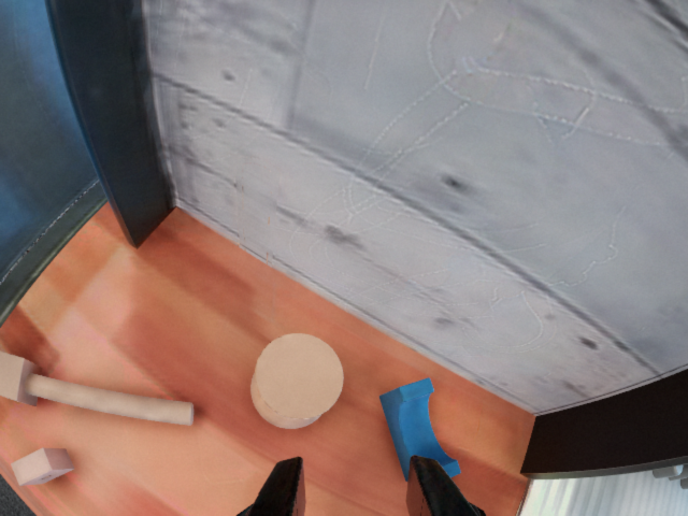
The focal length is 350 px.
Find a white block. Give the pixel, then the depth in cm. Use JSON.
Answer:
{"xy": [46, 468], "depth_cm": 11.3}

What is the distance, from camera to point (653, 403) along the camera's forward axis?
123 millimetres

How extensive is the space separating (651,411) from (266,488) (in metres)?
0.190

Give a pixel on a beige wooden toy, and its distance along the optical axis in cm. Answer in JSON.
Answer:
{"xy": [26, 389], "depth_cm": 13.5}

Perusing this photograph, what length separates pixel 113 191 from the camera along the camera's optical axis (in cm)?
16.3

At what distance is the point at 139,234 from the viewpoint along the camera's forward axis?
0.210 m

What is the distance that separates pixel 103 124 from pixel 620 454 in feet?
1.021

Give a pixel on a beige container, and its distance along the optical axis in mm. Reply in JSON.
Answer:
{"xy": [305, 367], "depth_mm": 154}

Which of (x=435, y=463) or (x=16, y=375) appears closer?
(x=435, y=463)

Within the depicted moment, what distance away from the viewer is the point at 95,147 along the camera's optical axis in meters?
0.132

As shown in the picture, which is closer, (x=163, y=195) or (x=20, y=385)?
(x=20, y=385)

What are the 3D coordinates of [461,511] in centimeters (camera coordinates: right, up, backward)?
(3.5, -7.5, -8.1)

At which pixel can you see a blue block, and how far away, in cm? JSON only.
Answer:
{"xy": [397, 404], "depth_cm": 18.2}

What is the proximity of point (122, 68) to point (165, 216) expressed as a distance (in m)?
0.129

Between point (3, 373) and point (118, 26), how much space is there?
0.641 ft

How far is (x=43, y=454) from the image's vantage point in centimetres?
11.6

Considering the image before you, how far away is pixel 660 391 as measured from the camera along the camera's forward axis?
122 mm

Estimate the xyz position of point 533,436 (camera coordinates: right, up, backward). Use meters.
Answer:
(0.140, -0.132, -0.208)

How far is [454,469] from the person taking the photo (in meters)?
0.159

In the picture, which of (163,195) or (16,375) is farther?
(163,195)

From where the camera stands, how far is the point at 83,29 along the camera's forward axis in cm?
8.7
